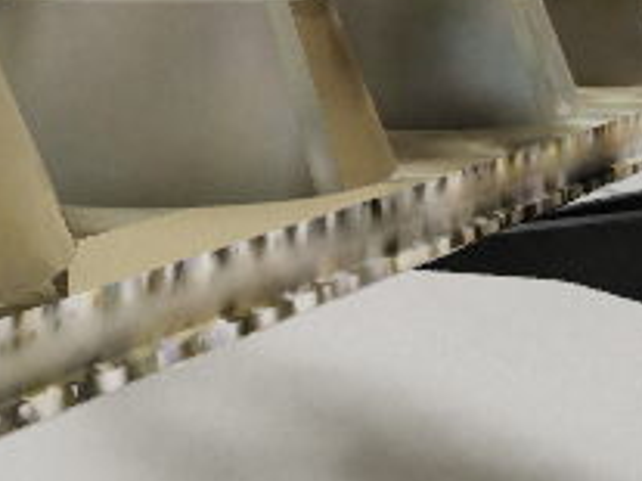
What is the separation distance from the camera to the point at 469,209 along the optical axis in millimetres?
201

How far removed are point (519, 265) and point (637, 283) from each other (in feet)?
0.07

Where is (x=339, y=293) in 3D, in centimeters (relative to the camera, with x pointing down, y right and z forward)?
(0.6, 0.2, 16.9)

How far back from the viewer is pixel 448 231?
19.5 cm

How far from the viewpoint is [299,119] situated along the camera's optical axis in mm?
190

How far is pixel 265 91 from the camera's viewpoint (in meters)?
0.19

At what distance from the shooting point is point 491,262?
0.22 meters

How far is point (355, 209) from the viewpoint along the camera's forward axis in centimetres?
17.3

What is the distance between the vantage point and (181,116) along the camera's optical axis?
0.596 feet

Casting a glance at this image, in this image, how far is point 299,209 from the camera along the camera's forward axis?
180mm

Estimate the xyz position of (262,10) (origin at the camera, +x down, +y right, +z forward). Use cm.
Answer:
(-3.1, -0.8, 19.0)

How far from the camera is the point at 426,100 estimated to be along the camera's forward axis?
0.25m

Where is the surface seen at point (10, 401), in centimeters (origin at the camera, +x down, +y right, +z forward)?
(1.4, -2.7, 12.2)

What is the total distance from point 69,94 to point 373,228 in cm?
4.4
